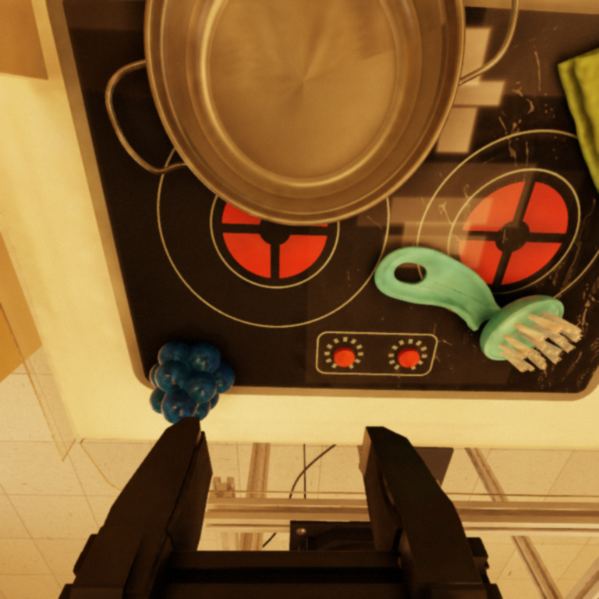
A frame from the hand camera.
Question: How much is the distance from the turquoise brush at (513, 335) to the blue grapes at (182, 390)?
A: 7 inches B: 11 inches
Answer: A: 7 inches

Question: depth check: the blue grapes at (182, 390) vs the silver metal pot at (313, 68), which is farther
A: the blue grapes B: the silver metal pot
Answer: A: the blue grapes

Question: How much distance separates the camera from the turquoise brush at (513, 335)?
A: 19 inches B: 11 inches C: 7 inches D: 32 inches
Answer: C: 7 inches

